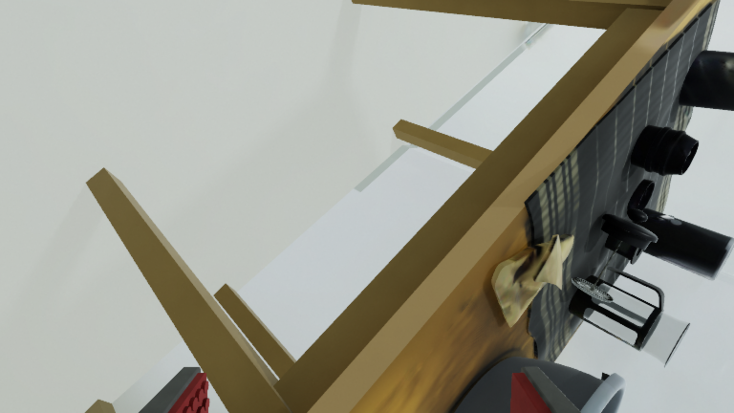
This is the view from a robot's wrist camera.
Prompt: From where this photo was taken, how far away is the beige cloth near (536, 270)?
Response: 17.1 inches.

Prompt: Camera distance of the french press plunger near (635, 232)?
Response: 21.9 inches.

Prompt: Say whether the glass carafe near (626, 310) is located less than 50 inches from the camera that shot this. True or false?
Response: True.

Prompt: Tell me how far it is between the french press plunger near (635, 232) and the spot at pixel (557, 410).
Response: 21.8 inches.

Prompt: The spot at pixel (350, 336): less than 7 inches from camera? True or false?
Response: False.

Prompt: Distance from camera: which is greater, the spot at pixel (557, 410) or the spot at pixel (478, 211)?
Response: The spot at pixel (478, 211).

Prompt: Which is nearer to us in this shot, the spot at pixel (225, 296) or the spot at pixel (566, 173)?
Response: The spot at pixel (566, 173).

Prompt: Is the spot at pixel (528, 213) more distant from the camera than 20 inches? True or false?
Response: False.

